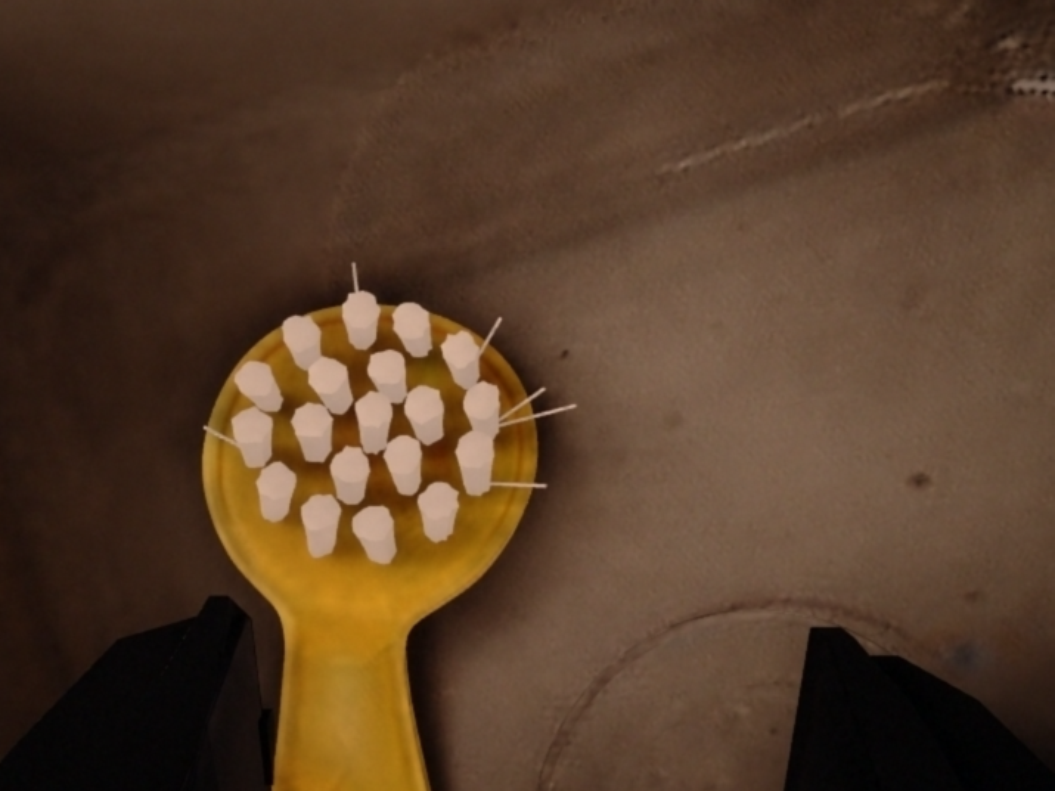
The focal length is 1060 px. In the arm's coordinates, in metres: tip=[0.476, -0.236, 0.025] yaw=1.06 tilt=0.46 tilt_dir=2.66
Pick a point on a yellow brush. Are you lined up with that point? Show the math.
Yellow brush: at (304, 480)
Where the gripper would land: (520, 615)
Error right in the picture ≈ -0.026 m
Error up in the picture ≈ 0.019 m
Picture right, in the arm's axes = (cos(yaw), sin(yaw)) = (cos(1.06), sin(1.06)) = (0.489, 0.872)
Picture up, in the arm's axes = (-sin(yaw), cos(yaw)) = (-0.872, 0.489)
Move = error right × picture right + error up × picture up = -0.026 × (0.489, 0.872) + 0.019 × (-0.872, 0.489) = (-0.029, -0.013) m
Target = tip + move = (0.476, -0.236) + (-0.029, -0.013) = (0.447, -0.249) m
Length of the move = √((-0.029)² + (-0.013)²) = 0.032 m
Lined up (within 0.02 m)? 0.032 ≥ 0.02, so no
